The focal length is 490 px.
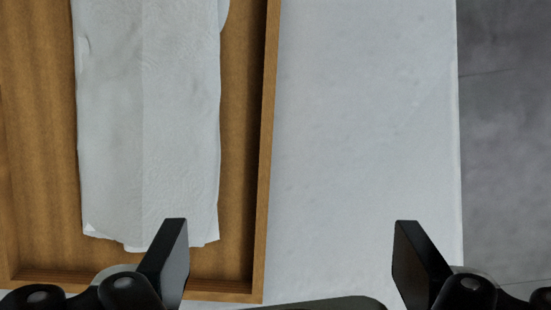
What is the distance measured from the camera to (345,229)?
364mm

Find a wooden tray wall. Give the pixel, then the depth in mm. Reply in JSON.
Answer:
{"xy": [218, 288], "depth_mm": 357}

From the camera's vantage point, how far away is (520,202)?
1281 millimetres

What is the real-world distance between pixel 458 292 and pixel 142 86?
0.775ft

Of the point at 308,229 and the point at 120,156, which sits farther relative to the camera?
the point at 308,229

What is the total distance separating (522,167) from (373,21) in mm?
1100

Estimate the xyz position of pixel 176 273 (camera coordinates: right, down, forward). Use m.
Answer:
(-0.030, 0.036, 0.147)

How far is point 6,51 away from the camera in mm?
317

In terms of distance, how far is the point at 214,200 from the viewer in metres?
0.326

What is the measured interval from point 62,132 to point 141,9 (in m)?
0.107

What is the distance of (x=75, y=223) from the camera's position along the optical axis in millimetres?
356

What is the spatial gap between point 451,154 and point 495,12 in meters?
0.936

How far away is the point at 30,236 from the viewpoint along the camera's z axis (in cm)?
35.9

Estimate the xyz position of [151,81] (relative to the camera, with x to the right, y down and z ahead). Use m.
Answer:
(-0.076, -0.045, 0.300)

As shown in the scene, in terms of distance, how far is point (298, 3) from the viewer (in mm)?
314

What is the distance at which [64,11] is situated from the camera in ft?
1.014

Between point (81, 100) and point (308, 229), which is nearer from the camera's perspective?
point (81, 100)
